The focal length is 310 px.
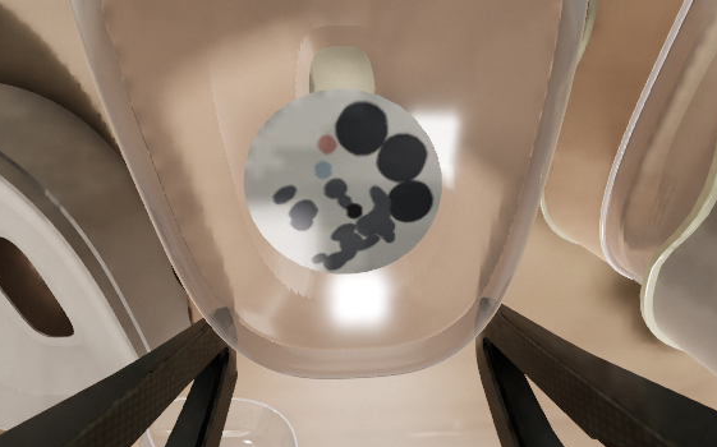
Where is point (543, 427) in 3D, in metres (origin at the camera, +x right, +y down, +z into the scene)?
(0.047, 0.052, 0.075)

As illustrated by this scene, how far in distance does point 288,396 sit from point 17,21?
0.19 m

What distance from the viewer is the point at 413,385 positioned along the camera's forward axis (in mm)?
172

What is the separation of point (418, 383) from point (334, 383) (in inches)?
1.90

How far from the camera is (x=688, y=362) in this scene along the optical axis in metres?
0.17

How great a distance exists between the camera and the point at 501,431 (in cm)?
7.9

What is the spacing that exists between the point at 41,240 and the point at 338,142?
105mm

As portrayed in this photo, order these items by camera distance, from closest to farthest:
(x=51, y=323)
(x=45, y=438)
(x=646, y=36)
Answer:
1. (x=45, y=438)
2. (x=646, y=36)
3. (x=51, y=323)

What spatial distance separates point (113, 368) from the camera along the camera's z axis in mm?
125

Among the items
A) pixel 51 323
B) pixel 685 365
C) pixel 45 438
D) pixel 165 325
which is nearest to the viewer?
pixel 45 438

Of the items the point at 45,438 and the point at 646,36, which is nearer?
the point at 45,438

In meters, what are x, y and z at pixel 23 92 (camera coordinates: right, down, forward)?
(-0.101, -0.039, 0.094)

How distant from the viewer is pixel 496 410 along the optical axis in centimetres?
8.2

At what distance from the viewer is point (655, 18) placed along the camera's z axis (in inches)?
2.77

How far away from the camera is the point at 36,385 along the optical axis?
0.423ft

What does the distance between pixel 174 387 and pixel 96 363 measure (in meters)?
0.10

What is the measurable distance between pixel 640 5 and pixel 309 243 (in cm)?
9.5

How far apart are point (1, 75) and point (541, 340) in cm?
16.6

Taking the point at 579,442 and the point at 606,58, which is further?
the point at 579,442

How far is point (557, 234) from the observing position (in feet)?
0.40

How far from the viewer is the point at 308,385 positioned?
0.17 m

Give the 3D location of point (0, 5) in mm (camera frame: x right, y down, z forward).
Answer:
(-97, -59, 86)

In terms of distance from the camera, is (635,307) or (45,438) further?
(635,307)
